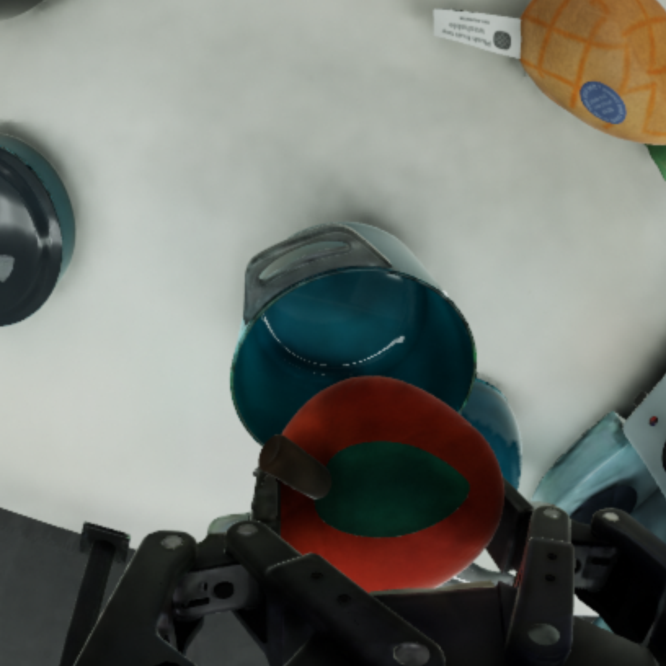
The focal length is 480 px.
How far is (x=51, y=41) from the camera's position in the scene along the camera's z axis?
0.616 feet

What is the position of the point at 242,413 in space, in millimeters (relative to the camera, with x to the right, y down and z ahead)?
(-43, 38, 219)

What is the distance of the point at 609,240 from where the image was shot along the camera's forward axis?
279 millimetres

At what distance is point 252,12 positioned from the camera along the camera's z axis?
0.199 metres

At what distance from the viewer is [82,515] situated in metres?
0.362

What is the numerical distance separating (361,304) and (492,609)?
0.214m

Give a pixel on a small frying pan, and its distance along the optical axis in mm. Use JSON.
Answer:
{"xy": [20, 147], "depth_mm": 199}

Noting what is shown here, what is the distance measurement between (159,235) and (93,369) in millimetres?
108

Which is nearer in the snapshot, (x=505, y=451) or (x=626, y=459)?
(x=505, y=451)

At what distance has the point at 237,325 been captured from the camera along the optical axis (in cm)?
28.6

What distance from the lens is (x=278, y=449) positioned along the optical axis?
12.5cm

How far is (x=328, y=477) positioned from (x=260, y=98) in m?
0.188

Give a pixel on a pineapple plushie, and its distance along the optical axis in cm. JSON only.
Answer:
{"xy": [622, 77], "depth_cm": 16.1}

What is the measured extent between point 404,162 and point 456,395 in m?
0.125

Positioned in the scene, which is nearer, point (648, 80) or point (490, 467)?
point (490, 467)

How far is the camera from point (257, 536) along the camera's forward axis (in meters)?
0.106

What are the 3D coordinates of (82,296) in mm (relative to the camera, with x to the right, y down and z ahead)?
(-152, -26, 263)

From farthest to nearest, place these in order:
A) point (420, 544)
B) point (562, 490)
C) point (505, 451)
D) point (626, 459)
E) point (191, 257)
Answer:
point (562, 490), point (626, 459), point (505, 451), point (191, 257), point (420, 544)

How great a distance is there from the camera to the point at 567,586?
0.080 metres
